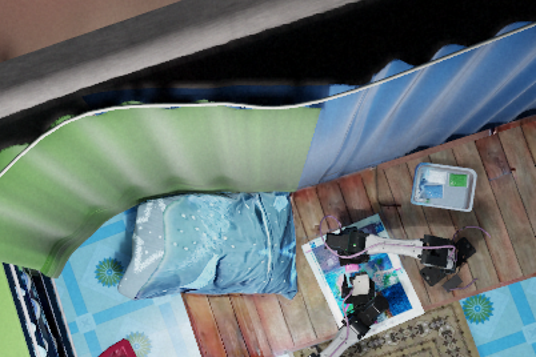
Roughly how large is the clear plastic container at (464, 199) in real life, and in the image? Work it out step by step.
Real size ≈ 20.8 cm
Endpoints: (413, 182), (474, 190)
Apparent size = √((474 − 413)² + (190 − 182)²) = 62 px
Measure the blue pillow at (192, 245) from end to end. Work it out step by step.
Real size ≈ 58.7 cm
Endpoints: (132, 246), (295, 245)
Apparent size = √((295 − 132)² + (246 − 245)²) = 163 px
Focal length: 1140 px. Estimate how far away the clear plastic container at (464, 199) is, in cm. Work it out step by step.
Distance = focal length × real size ÷ apparent size = 1140 × 20.8 ÷ 62 = 382.5 cm
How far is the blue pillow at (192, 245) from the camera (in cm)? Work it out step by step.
Distance = focal length × real size ÷ apparent size = 1140 × 58.7 ÷ 163 = 410.5 cm
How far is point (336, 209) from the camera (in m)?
4.05
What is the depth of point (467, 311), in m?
4.29
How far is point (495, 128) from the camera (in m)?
4.00
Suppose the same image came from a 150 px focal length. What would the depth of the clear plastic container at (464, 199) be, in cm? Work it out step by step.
Distance = focal length × real size ÷ apparent size = 150 × 20.8 ÷ 62 = 50.3 cm
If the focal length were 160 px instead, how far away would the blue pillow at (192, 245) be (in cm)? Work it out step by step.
Distance = focal length × real size ÷ apparent size = 160 × 58.7 ÷ 163 = 57.6 cm
